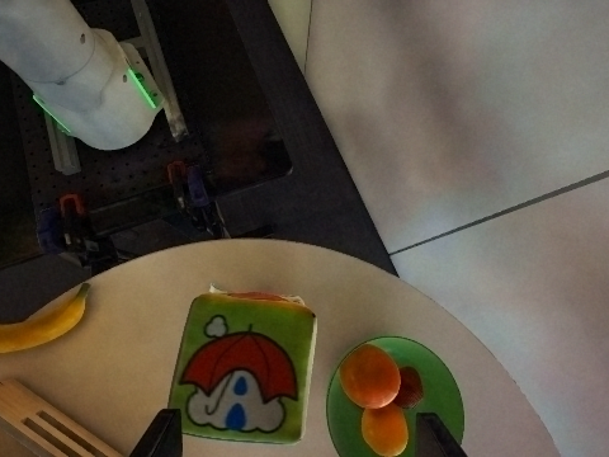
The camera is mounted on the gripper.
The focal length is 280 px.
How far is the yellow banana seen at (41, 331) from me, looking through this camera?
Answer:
13.0 in
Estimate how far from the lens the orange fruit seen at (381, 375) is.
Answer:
12.4 in
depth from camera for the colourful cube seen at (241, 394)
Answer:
6.2 in
